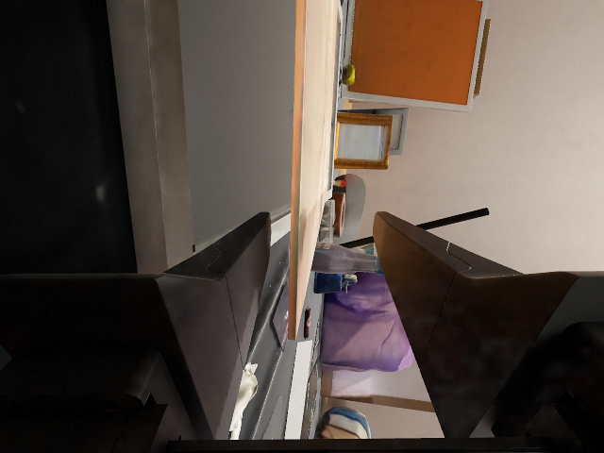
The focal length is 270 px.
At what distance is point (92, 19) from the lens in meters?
0.11

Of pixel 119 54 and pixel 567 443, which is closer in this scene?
pixel 567 443

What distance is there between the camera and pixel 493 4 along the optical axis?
1182 millimetres

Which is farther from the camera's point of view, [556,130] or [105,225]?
[556,130]

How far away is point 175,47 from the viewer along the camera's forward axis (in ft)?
0.42

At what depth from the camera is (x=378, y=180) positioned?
134.5 cm

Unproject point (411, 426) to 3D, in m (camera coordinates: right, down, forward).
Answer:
(0.568, 1.040, 1.386)

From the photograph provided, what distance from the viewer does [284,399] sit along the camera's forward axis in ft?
1.63

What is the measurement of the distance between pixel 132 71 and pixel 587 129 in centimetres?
167.7

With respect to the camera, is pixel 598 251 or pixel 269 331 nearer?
pixel 269 331

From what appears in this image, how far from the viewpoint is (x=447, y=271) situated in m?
0.06

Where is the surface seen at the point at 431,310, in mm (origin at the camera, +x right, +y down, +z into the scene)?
(35, 22, 71)

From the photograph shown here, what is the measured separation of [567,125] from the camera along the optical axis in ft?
3.76

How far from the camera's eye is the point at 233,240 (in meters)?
0.08

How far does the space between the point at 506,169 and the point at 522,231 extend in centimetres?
29.3

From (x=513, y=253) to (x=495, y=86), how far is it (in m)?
0.76

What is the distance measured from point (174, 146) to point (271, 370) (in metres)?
0.36
